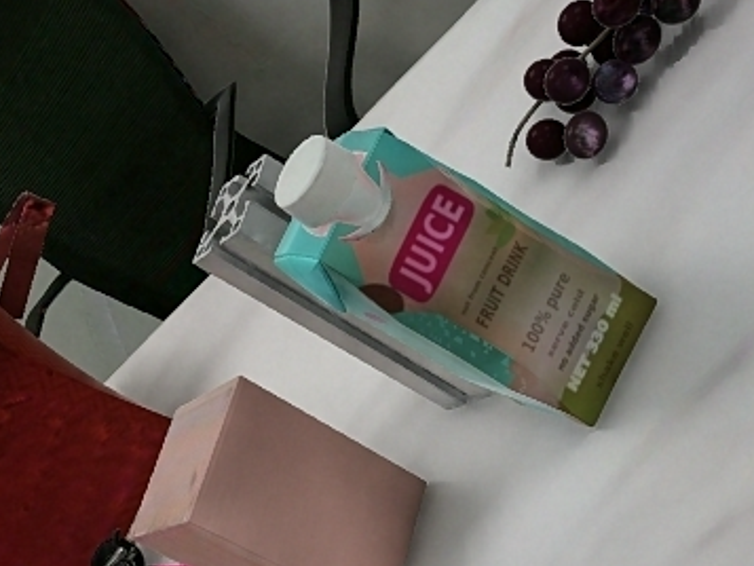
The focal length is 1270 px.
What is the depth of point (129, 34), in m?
1.512
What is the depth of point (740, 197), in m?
0.454
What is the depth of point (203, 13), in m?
1.622
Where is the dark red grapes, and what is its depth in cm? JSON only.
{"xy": [619, 47], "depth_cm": 53.5}
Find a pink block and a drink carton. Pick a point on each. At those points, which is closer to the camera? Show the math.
Pink block: pixel (309, 491), depth: about 51.4 cm
Drink carton: pixel (484, 305), depth: about 43.7 cm
Depths: 43.7 < 51.4
Answer: drink carton
